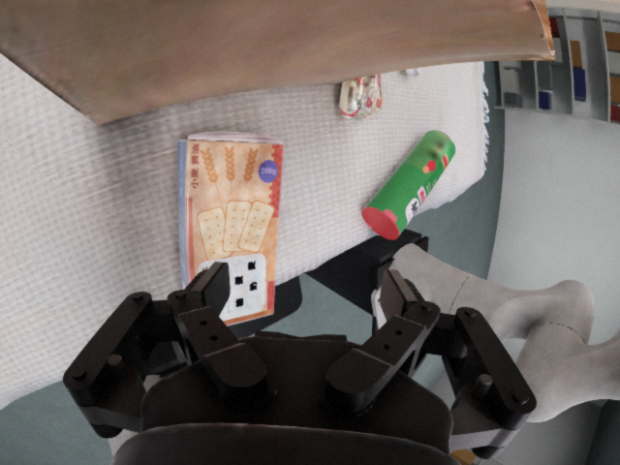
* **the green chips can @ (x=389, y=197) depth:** 15.0 in
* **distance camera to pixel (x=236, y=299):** 10.9 in
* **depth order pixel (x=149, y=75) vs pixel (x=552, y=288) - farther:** pixel (x=552, y=288)
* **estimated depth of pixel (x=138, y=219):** 9.2 in
